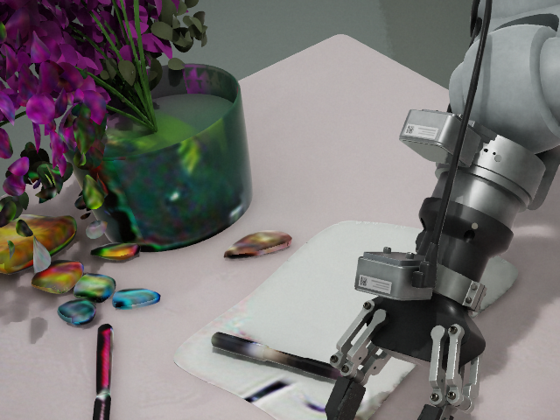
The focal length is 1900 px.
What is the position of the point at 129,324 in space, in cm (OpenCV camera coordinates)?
(-12.7, 9.6, 159.9)

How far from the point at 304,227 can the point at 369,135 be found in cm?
15.6

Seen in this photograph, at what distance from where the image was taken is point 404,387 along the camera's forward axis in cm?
143.5

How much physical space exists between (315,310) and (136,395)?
6.36 inches

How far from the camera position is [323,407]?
4.709 feet

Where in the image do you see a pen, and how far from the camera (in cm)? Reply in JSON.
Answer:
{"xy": [276, 358], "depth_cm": 148.7}

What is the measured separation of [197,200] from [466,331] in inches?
16.52

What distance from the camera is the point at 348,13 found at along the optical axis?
320.7 centimetres

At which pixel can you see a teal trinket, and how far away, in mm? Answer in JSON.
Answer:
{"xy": [70, 314], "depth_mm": 1619}

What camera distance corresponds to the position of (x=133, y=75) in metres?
1.676

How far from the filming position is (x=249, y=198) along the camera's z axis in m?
1.718

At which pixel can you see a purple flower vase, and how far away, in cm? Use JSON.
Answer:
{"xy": [185, 147], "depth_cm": 162.6}

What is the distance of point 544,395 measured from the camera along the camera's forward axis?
138.7cm

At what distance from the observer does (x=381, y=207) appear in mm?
1662

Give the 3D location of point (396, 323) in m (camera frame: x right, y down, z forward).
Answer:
(0.082, 0.080, 1.336)

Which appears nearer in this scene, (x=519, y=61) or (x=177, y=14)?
(x=519, y=61)

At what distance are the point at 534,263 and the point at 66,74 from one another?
416 millimetres

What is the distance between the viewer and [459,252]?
132.3cm

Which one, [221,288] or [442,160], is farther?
[221,288]

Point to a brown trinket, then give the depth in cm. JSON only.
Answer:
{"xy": [262, 239], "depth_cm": 164.7}

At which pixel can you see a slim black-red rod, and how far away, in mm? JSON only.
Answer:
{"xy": [101, 366], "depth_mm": 1543}

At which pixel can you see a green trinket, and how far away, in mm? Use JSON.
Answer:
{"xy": [86, 287], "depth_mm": 1649}

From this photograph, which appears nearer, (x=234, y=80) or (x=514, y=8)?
(x=514, y=8)
